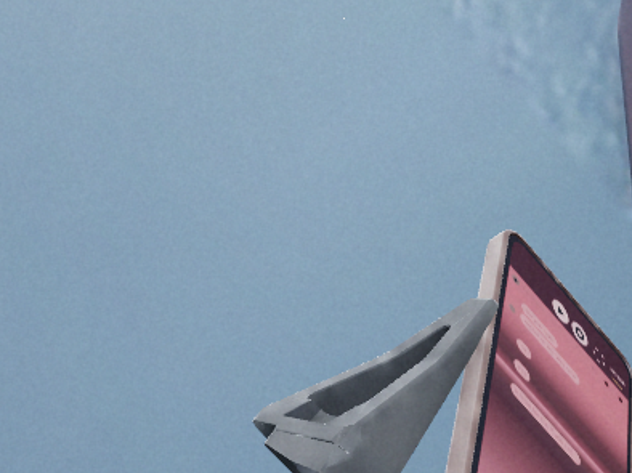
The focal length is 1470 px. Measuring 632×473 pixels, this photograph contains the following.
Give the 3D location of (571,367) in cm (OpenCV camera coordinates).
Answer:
(8.4, 4.3, 48.0)

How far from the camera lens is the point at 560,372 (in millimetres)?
471

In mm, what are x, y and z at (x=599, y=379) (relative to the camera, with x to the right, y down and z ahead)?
(96, 48, 493)

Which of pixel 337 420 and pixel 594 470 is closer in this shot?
pixel 337 420

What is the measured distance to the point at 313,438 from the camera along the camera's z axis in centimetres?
41.5

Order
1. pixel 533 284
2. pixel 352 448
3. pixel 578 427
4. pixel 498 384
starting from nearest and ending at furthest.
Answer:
pixel 352 448
pixel 498 384
pixel 578 427
pixel 533 284

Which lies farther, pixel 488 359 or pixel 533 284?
pixel 533 284

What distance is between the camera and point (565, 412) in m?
0.458

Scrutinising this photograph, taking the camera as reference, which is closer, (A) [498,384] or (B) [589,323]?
(A) [498,384]

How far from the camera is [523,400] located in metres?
0.439

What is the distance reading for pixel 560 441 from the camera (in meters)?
0.444

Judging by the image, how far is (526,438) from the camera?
428 millimetres

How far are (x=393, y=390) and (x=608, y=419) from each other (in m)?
0.097

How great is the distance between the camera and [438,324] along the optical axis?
0.459 meters

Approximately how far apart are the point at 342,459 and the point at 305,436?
0.022 m

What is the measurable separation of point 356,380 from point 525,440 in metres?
0.058

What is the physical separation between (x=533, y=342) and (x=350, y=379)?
0.061m

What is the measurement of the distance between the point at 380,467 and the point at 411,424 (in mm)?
18

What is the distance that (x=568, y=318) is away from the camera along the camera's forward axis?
1.639 feet

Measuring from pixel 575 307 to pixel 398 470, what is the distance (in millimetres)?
128

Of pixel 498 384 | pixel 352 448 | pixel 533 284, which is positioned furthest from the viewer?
pixel 533 284

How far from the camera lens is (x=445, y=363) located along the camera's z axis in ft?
1.416

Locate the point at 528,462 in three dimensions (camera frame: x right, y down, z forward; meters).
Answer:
(0.061, 0.065, 0.421)
